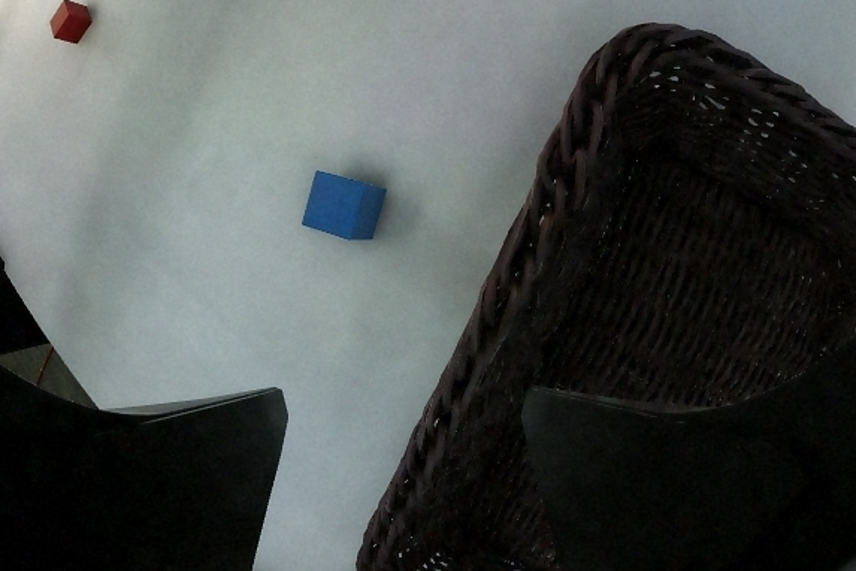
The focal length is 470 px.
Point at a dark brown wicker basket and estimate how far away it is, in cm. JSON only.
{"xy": [445, 508], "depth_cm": 23.9}
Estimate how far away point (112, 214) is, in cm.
32.3
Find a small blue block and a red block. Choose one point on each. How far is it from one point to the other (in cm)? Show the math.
Small blue block: pixel (348, 215), depth ≈ 22.4 cm
Red block: pixel (69, 24), depth ≈ 28.9 cm
Difference in the image plane ≈ 35.0 cm
Depth difference = 28.9 − 22.4 = 6.5 cm
Total distance = √(difference in the image plane² + depth difference²) = √(35.0² + 6.5²) = 35.6 cm
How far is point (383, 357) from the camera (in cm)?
26.4
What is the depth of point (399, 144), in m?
0.24
